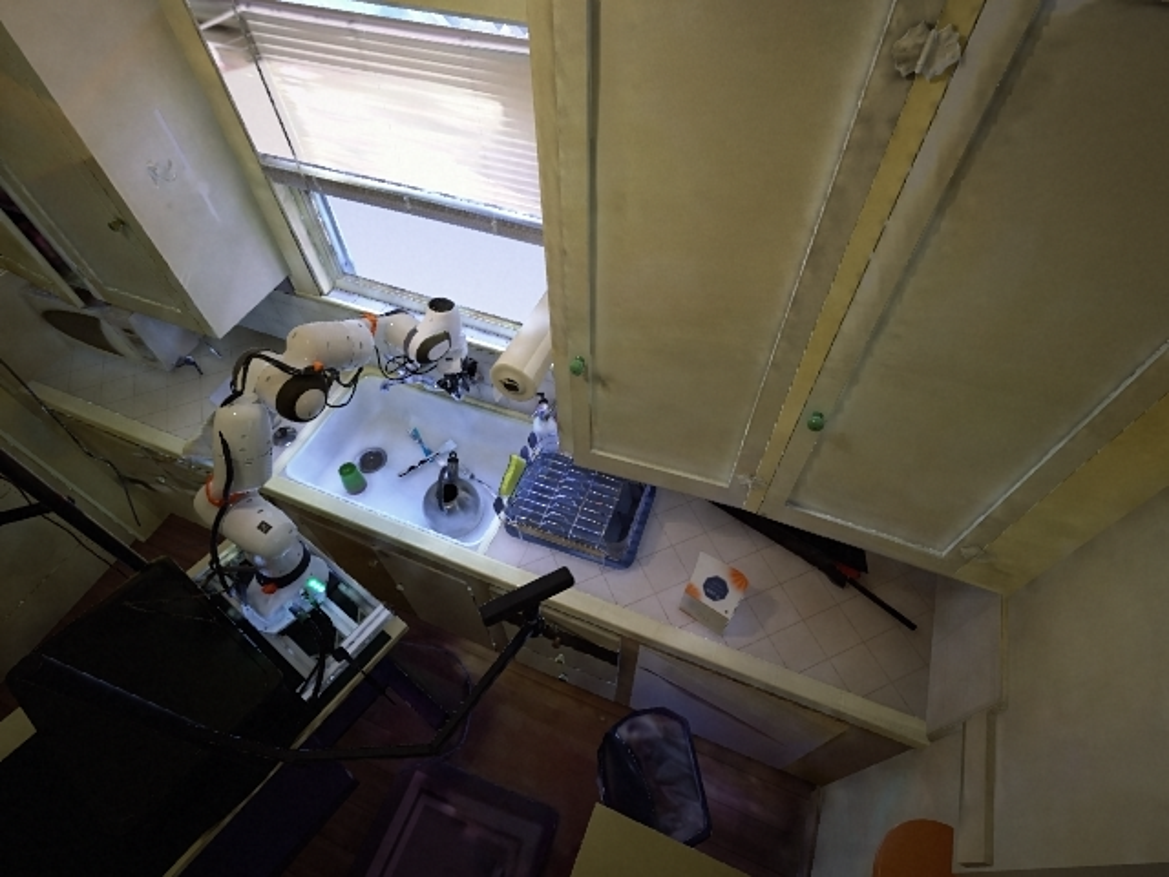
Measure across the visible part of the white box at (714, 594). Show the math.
Physical size ≈ 13.2 cm
Opposite edges: (688, 581), (737, 607)
Size in the image = √((737 - 688)² + (607 - 581)²) = 55 px
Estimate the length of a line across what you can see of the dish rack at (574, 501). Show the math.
Physical size ≈ 41.4 cm
Opposite edges: (519, 478), (640, 539)
Size in the image = √((640 - 519)² + (539 - 478)²) = 136 px
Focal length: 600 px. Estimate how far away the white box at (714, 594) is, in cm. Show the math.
Depth = focal length × physical size / size in the image = 600 × 13.2 / 55 = 144.0 cm
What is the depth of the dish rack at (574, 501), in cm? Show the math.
Depth = focal length × physical size / size in the image = 600 × 41.4 / 136 = 182.6 cm
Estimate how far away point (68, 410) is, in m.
2.060
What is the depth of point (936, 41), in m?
0.616
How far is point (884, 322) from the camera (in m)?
0.901
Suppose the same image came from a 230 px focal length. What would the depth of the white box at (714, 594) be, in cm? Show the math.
Depth = focal length × physical size / size in the image = 230 × 13.2 / 55 = 55.2 cm
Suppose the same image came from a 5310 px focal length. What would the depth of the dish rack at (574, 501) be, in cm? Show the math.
Depth = focal length × physical size / size in the image = 5310 × 41.4 / 136 = 1616.4 cm
